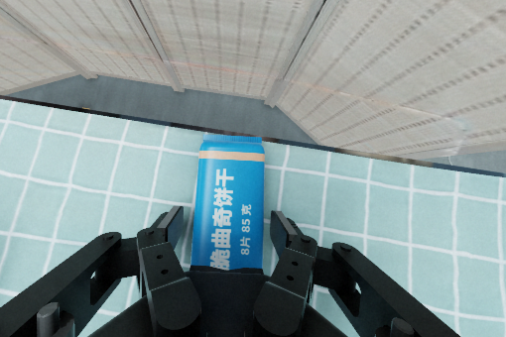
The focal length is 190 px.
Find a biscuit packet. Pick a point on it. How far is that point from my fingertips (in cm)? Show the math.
Where the fingertips would meet: at (226, 222), depth: about 14.6 cm
Biscuit packet: at (225, 237), depth: about 13.2 cm
Ahead = object depth - fingertip depth = 13.2 - 14.6 = -1.4 cm
Right of the fingertips: about -0.1 cm
Down from the fingertips: about 0.7 cm
Straight-line distance = sqrt(ahead^2 + right^2 + down^2) = sqrt((-1.4)^2 + (-0.1)^2 + 0.7^2) = 1.6 cm
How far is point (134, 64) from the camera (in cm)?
82.5
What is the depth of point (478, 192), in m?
0.17
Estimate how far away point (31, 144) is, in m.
0.18
